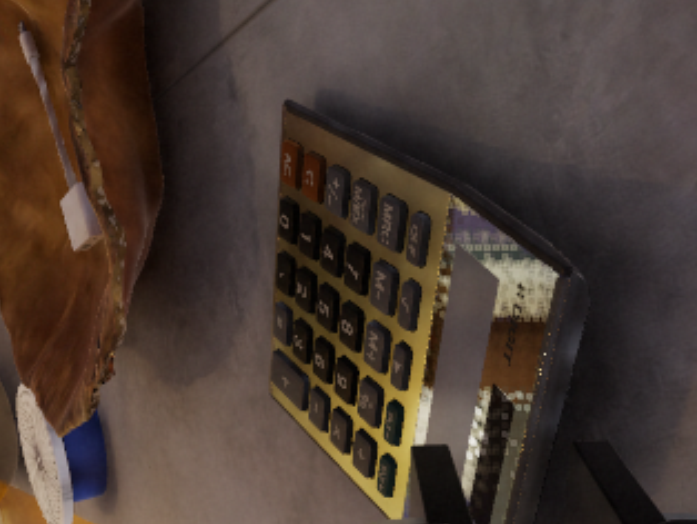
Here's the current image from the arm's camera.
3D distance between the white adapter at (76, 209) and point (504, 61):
28.4 cm
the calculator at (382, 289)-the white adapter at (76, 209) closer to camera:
the calculator
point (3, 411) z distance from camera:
77.6 cm
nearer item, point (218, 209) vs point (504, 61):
point (504, 61)
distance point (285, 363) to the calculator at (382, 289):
7.0 cm
